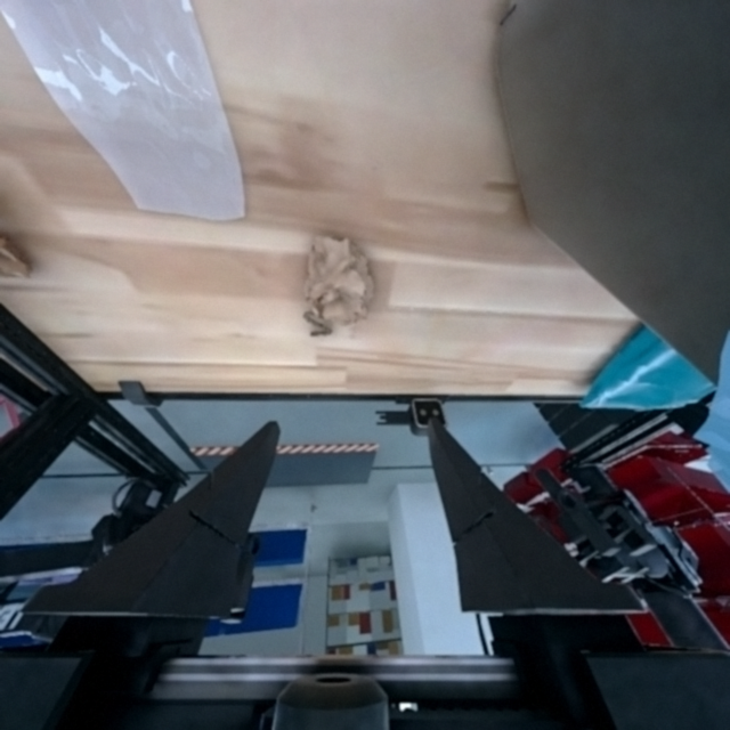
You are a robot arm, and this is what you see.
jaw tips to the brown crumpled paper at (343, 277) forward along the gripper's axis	4.0 in
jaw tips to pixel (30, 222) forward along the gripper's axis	4.8 in
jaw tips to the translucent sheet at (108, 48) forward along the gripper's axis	4.7 in
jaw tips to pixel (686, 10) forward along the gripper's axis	0.9 in
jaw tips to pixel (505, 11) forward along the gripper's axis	5.6 in
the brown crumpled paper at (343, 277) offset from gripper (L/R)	left: 0.4 in
